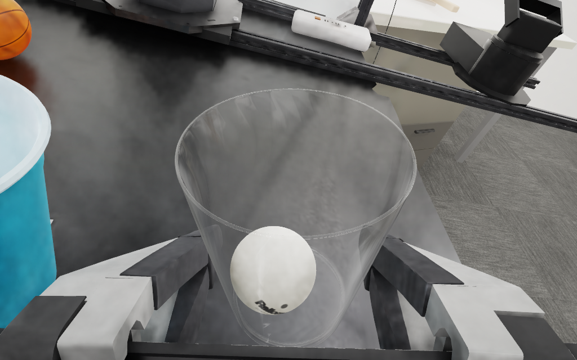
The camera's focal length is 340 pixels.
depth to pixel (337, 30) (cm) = 59
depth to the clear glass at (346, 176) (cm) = 15
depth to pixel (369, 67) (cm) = 52
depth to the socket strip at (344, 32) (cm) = 59
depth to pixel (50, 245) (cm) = 16
